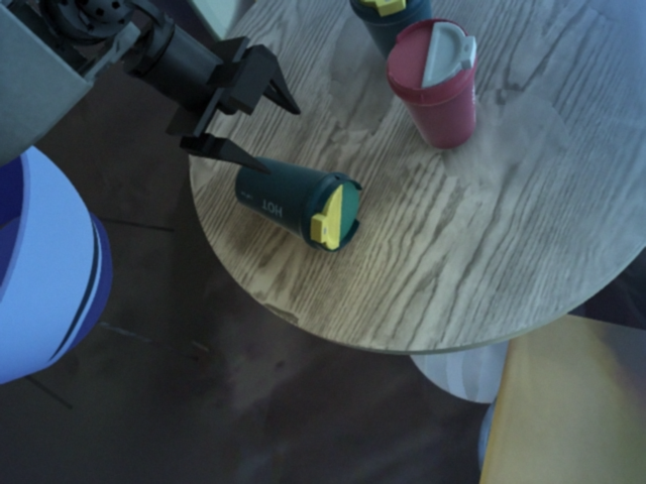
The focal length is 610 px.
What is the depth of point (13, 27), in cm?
45.8
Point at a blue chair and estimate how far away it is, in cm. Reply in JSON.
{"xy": [45, 250], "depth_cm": 129.5}
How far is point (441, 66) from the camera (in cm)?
56.6
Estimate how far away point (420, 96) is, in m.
0.568
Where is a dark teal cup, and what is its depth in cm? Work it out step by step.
Position in the image: (282, 195)
Opposite edges: (265, 218), (287, 162)
Span in the image = √((287 - 265)² + (218 - 162)²) = 60 px
Actual span ≈ 6.8 cm
Distance = focal length × actual span / span in the image = 610 × 6.8 / 60 = 69.1 cm
